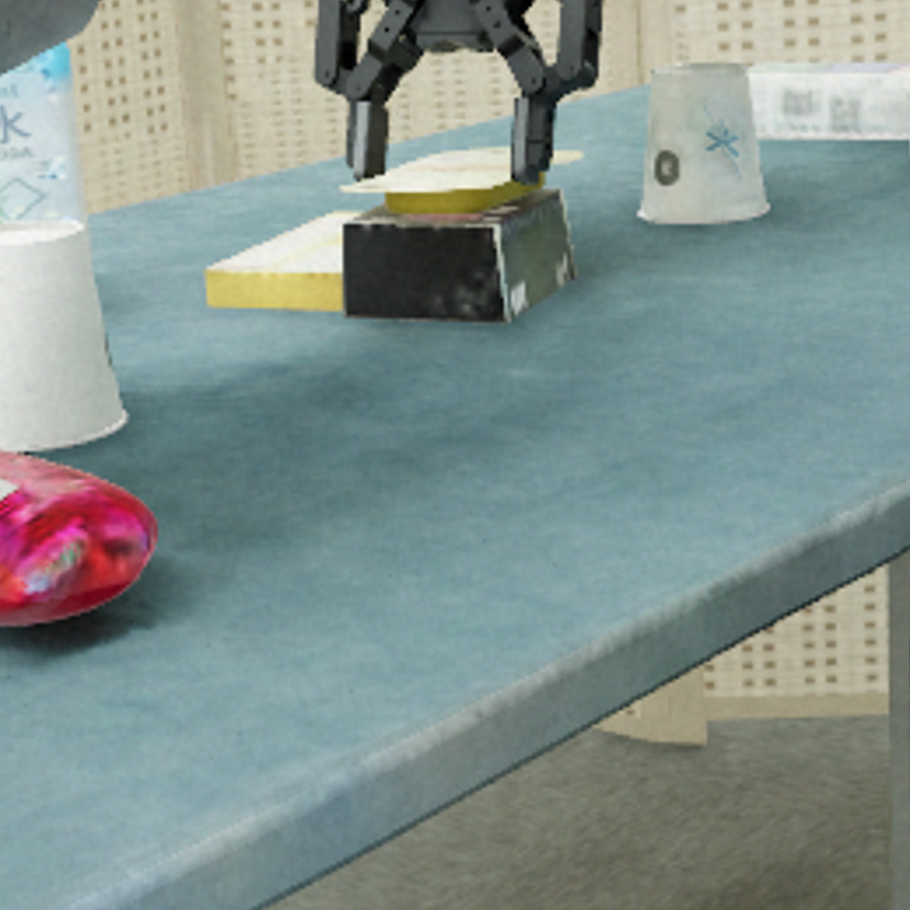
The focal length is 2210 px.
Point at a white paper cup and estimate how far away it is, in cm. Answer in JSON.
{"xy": [701, 145], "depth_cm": 120.2}
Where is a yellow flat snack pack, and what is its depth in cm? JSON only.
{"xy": [435, 194], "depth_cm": 101.9}
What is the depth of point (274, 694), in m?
0.607
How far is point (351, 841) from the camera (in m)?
0.562
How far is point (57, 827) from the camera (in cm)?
53.6
